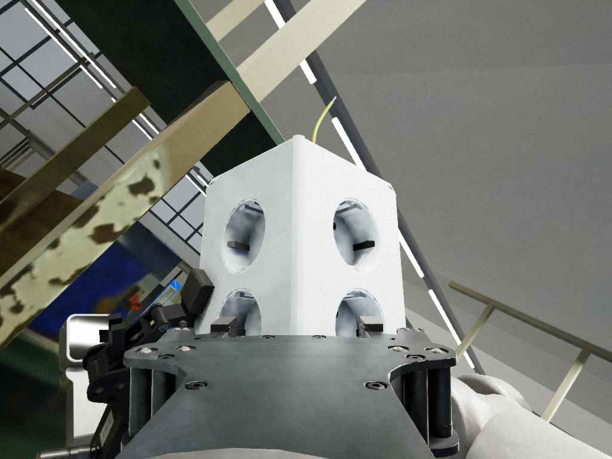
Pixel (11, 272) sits 35.3 cm from the camera.
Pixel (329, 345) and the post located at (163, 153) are 33.1 cm apart.
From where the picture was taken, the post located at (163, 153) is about 38.1 cm away.
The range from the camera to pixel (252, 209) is 20.8 cm.
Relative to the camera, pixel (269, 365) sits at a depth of 9.0 cm.
